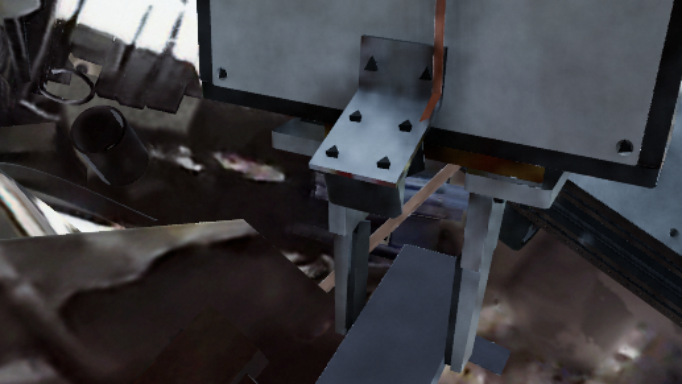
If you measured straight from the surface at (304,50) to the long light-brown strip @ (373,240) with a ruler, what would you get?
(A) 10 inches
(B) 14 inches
(B) 14 inches
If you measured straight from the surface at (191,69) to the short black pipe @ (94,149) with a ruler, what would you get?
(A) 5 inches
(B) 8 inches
(B) 8 inches
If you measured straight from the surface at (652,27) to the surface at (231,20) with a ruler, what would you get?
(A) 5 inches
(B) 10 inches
(A) 5 inches
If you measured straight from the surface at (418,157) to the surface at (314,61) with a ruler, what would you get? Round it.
2 inches
